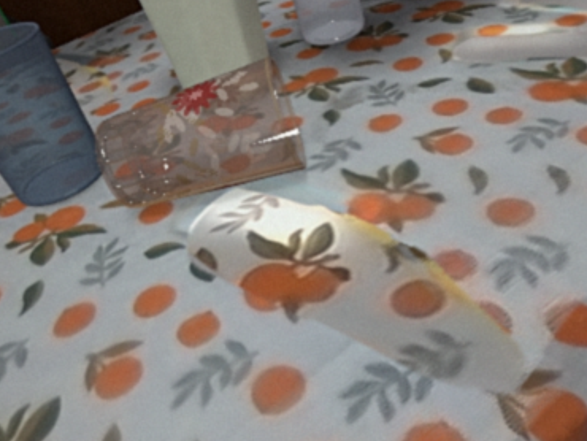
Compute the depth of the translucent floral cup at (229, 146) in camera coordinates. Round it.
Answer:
It's 30 cm away.
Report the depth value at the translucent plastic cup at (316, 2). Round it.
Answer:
44 cm or so.
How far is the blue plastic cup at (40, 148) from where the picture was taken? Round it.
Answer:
The depth is 35 cm.
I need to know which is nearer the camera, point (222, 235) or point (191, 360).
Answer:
Looks like point (191, 360).
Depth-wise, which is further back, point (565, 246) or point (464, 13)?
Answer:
Point (464, 13) is more distant.
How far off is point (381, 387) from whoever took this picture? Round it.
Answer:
Point (381, 387) sits about 20 cm away.
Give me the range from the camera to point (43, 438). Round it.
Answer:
That's 23 cm.
